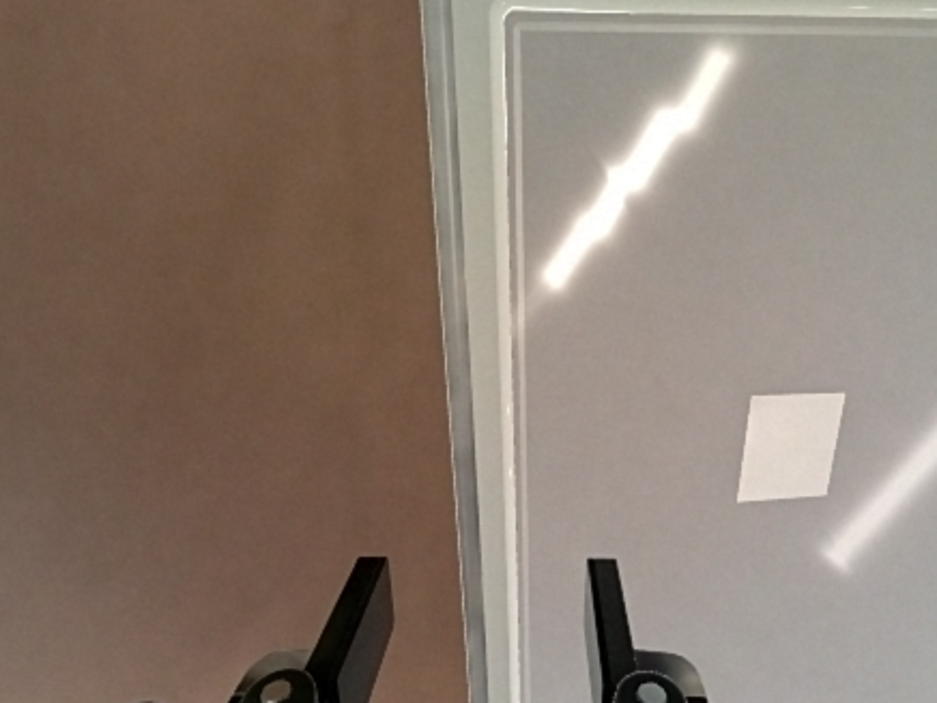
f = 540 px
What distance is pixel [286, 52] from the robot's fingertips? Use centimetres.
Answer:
~15.9 centimetres.
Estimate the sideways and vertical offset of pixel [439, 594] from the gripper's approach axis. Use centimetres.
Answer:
2.8 centimetres to the left; 6.0 centimetres down.
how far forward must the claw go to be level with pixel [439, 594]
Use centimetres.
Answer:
~7.0 centimetres.
